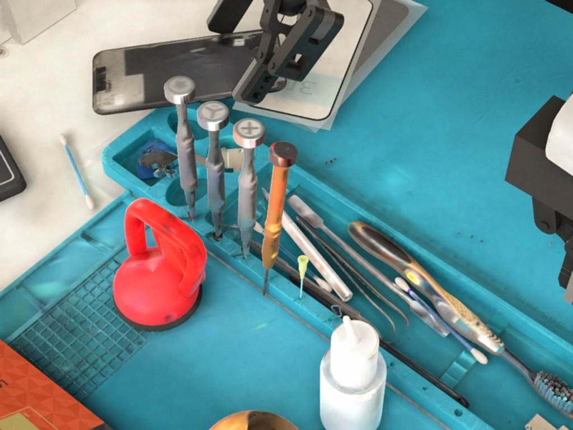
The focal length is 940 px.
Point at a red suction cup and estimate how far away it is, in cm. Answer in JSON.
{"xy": [172, 286], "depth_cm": 60.1}
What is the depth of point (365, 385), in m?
0.515
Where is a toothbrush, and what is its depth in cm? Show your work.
Location: (478, 328)
Edge pixels: (454, 329), (470, 310)
Size in pixels = √((470 − 454)² + (329 − 310)²) = 25 px
Actual size ≈ 1.6 cm
Distance from the camera = focal length × actual size ÷ size in pixels = 940 × 1.6 ÷ 25 = 60.2 cm
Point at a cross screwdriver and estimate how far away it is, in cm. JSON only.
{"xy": [251, 136], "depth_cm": 53.2}
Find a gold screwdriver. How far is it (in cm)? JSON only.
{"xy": [283, 160], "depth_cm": 53.0}
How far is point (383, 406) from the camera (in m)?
0.572
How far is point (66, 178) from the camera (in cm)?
69.1
